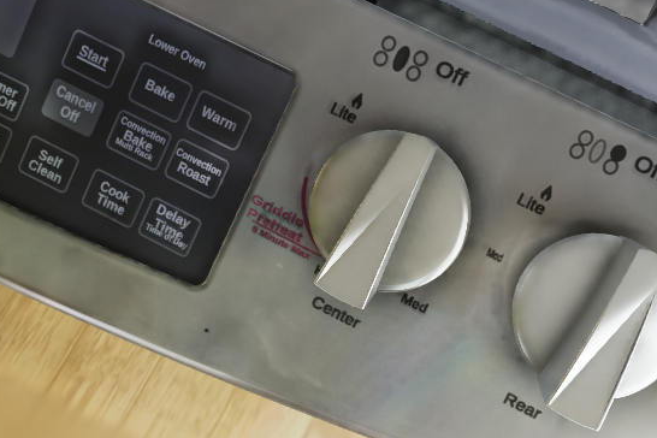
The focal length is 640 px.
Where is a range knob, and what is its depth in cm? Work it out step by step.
Pixel: (601, 345)
Opposite edges: (537, 255), (650, 383)
Size in pixels = √((650 − 537)² + (383 − 255)²) = 171 px
True size ≈ 5.1 cm
Distance = focal length × true size / size in pixels = 640 × 5.1 / 171 = 19.1 cm
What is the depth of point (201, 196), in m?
0.22
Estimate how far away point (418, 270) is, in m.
0.20
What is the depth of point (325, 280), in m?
0.18
